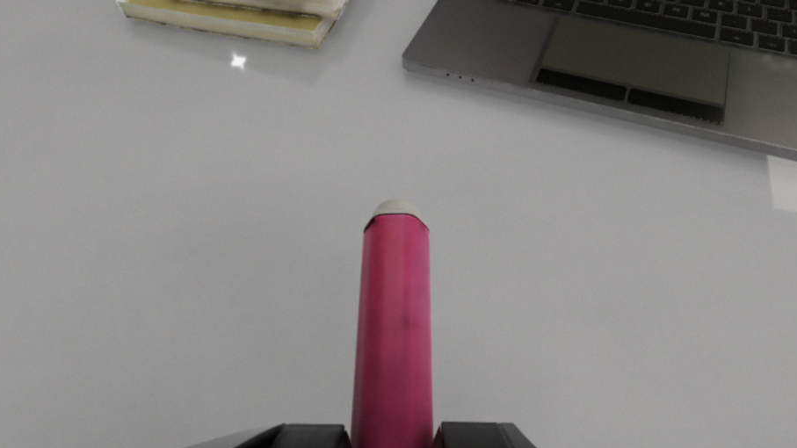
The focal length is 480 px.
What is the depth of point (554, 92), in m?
0.283
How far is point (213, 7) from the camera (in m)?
0.330
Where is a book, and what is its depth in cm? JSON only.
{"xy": [310, 31], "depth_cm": 31.5}
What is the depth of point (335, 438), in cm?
7.3
